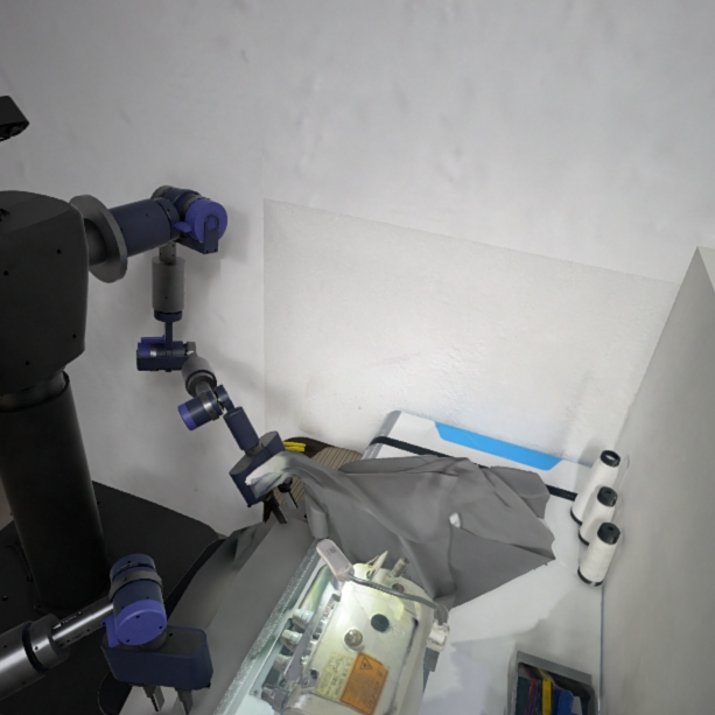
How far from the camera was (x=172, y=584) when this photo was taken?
4.649 feet

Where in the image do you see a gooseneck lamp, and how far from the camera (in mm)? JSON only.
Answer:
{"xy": [341, 573], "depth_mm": 713}

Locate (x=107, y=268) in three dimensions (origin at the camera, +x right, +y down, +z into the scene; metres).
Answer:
(-0.497, -0.176, 1.155)

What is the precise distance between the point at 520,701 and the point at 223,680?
0.502 meters

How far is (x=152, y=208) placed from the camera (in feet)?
3.917

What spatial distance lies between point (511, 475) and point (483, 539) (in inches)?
8.08

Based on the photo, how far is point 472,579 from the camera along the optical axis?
1.068 metres

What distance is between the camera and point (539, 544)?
1.151 m

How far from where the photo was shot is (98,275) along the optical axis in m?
1.191

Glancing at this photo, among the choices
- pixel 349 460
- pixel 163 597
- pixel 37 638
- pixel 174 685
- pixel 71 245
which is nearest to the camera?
pixel 37 638

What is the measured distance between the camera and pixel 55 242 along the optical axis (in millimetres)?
952

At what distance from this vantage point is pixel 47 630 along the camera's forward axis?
0.725m

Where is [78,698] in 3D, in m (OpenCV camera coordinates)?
(-0.567, 0.694, 1.180)

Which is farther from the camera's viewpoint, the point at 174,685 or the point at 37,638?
the point at 174,685

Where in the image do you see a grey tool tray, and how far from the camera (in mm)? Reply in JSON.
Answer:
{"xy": [538, 668], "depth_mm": 889}

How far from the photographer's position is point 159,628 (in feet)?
2.416

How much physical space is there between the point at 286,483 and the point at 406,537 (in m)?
0.293

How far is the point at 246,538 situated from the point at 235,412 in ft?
0.958

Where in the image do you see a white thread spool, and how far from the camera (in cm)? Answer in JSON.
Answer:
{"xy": [603, 555], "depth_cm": 103.7}

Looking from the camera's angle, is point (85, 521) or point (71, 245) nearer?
point (71, 245)
